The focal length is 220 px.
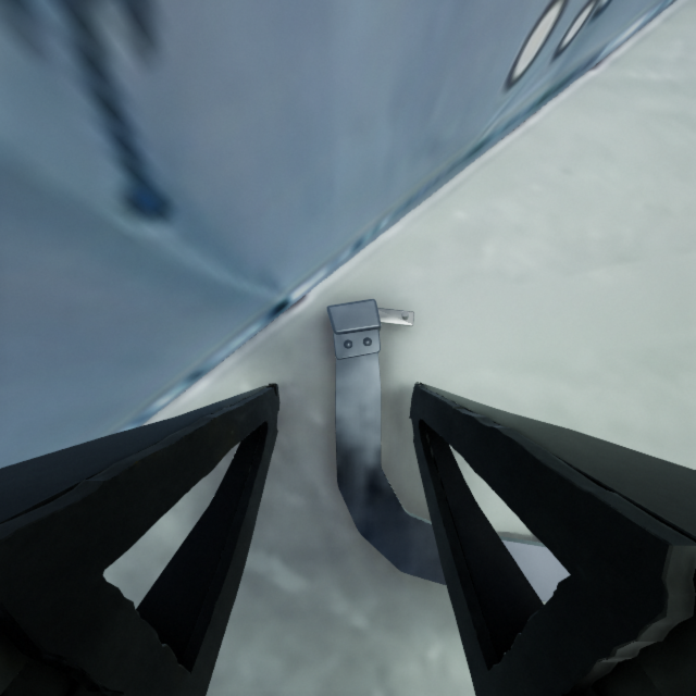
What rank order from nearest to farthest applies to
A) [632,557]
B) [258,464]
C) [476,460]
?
[632,557]
[476,460]
[258,464]

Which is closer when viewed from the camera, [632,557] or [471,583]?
[632,557]

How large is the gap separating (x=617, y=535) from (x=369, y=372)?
0.075 m

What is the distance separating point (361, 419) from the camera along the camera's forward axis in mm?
90

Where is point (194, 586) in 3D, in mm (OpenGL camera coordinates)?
(-33, -51, -48)

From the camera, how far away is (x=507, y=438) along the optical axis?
0.112 ft

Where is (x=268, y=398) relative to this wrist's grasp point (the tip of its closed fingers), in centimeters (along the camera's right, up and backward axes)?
(-2.5, 0.3, 1.1)

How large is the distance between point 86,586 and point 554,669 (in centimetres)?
5.6

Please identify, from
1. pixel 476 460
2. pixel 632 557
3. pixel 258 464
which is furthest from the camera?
pixel 258 464

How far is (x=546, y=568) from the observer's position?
78 millimetres

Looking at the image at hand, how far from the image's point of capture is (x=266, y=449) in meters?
0.072

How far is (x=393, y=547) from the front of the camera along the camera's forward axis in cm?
8.1

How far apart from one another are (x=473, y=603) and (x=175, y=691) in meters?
0.055

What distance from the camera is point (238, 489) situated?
2.40 inches

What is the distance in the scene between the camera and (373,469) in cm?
8.6

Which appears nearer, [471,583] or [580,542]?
[580,542]

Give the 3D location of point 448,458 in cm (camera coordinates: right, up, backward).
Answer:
(3.0, -3.3, -6.6)

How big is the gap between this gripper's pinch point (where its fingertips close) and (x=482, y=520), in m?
0.051

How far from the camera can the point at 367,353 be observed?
9.4 cm

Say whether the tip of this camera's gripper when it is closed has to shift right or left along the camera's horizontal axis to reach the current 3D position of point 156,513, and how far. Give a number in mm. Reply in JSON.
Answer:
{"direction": "left", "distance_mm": 26}

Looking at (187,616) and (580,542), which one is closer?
(580,542)

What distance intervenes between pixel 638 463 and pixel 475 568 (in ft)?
0.138

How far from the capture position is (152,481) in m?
0.031

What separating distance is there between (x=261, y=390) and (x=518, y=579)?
7.8cm

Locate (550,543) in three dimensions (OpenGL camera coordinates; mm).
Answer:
(25, -24, -28)

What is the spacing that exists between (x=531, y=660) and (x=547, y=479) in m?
0.027
